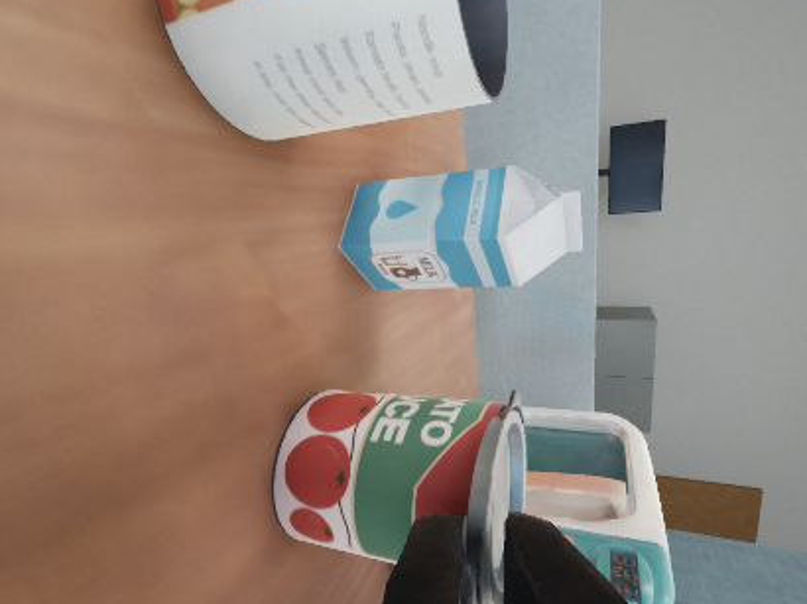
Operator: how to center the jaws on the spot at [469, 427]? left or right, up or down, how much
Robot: Correction is 1mm left and 25mm up.
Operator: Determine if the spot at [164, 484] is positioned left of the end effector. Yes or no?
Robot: Yes
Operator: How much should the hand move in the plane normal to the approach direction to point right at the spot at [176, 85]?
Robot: You'd move 85mm left and 127mm up.
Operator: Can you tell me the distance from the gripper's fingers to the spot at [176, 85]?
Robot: The gap is 153mm.
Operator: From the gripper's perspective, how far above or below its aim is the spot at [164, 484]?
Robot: About 16mm up.
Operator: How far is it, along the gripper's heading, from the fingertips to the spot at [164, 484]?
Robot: About 6mm.
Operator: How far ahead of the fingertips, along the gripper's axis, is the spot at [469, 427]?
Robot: Roughly 31mm ahead of the tips.
